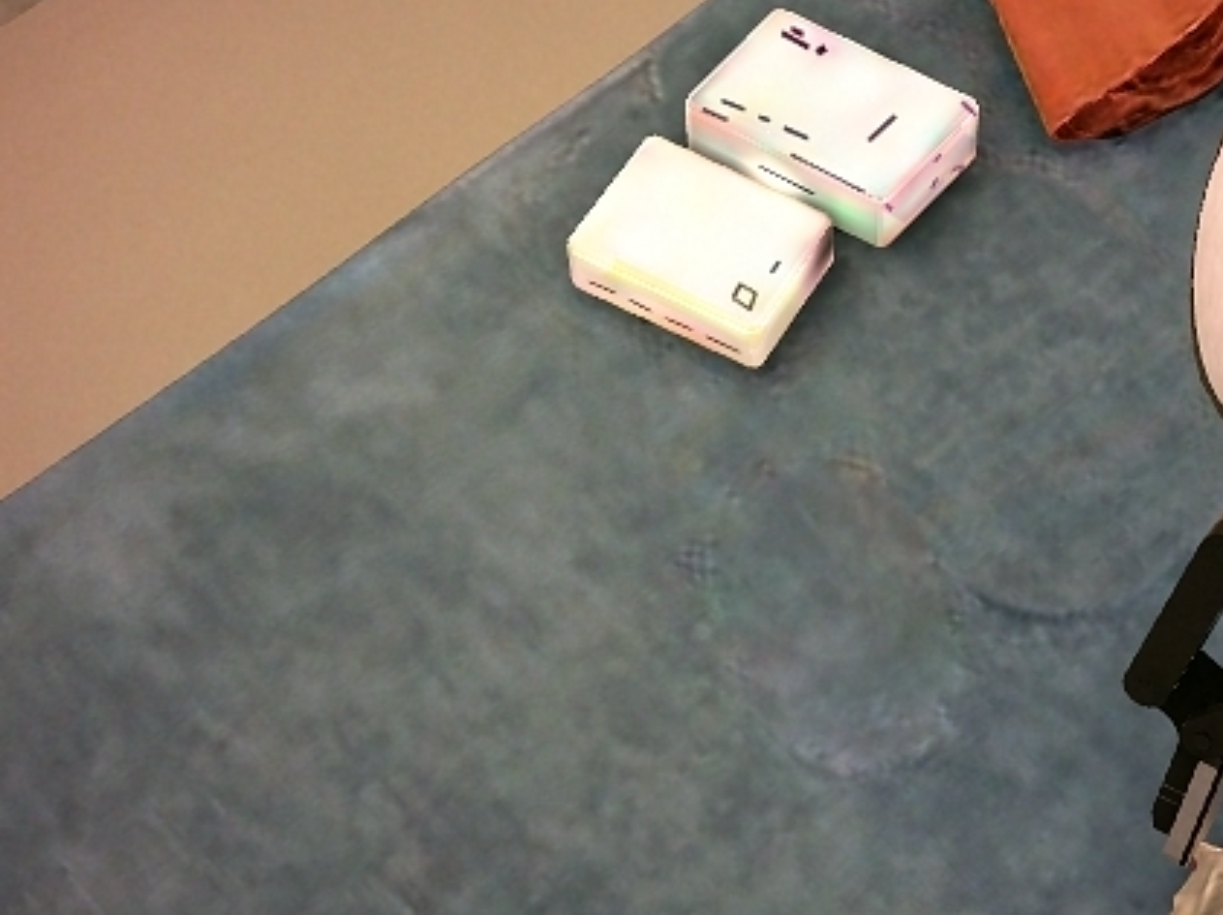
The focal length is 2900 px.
Let's figure out how wide the small white box at [727, 289] is. Report lengths in inches. Answer in JSON.
Answer: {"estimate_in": 2.9}
What's the range from the camera to the small white box at [727, 289], in inches? Answer in JSON.
Answer: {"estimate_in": 35.9}
